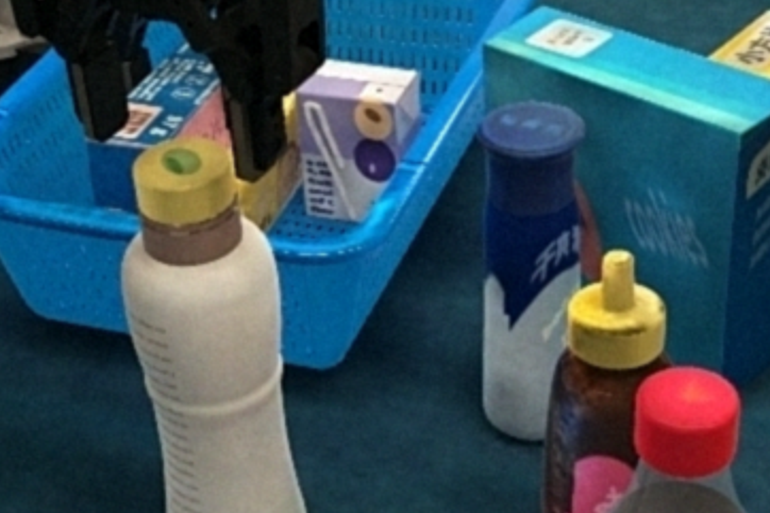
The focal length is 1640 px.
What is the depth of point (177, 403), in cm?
70.2
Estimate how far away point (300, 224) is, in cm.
100.8
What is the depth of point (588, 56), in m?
0.82
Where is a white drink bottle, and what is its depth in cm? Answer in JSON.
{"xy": [201, 307], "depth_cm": 66.5}
